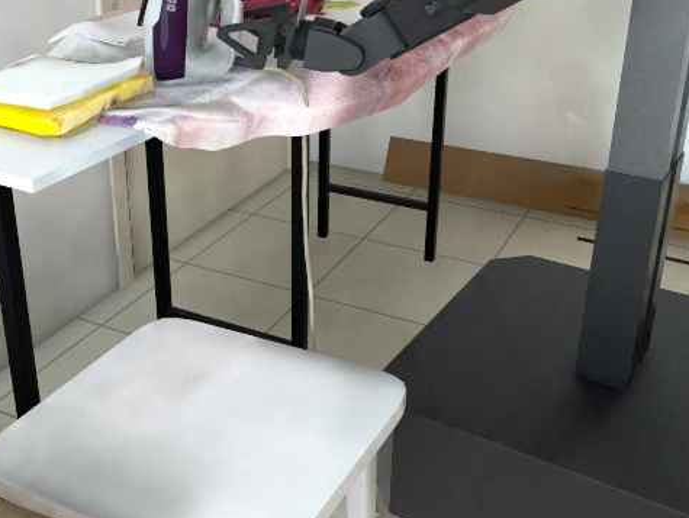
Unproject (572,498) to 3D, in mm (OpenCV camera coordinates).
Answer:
(311, 328, 1289)

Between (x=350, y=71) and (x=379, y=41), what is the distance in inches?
2.25

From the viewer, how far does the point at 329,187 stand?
7.880 ft

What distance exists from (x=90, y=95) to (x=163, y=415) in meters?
0.412

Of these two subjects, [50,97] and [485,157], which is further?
[485,157]

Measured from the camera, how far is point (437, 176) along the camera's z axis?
2253mm

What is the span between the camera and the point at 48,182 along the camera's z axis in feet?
3.024

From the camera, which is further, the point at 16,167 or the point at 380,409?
the point at 380,409

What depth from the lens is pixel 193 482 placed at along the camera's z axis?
3.350ft

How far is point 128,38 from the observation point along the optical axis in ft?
4.589

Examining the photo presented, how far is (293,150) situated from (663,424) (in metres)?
0.707

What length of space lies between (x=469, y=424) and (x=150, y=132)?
0.646 m

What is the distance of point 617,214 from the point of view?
1.338 meters

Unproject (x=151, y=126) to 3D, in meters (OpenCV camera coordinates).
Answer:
(-0.233, -0.159, 1.053)

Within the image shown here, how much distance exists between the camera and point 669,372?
149.7cm

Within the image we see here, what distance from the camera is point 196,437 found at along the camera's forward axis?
3.581 ft

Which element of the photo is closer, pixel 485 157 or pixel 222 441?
pixel 222 441
